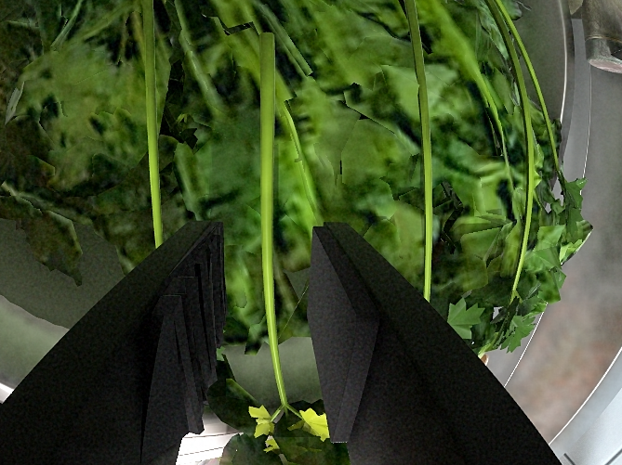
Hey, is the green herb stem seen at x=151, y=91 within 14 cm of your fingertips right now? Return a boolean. true
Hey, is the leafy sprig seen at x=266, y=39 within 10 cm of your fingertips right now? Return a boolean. true
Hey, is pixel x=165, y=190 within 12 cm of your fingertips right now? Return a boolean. true
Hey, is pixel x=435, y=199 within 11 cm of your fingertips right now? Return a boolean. true
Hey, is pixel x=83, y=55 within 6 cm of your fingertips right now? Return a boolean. false
